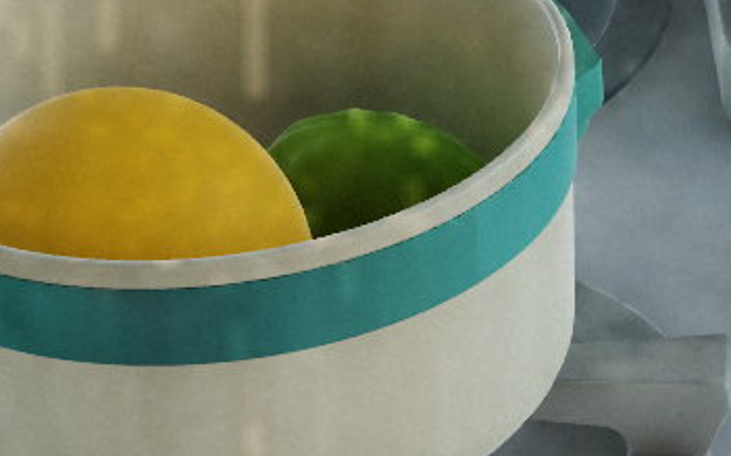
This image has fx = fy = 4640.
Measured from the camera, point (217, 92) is 84.4 cm away.
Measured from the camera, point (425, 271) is 73.8 cm away.
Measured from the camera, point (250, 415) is 74.0 cm away.
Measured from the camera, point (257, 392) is 73.8 cm away.
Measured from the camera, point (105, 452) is 74.7 cm away.
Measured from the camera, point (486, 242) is 74.5 cm away.
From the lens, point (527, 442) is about 83.0 cm away.
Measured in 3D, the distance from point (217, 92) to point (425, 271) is 11.7 cm.
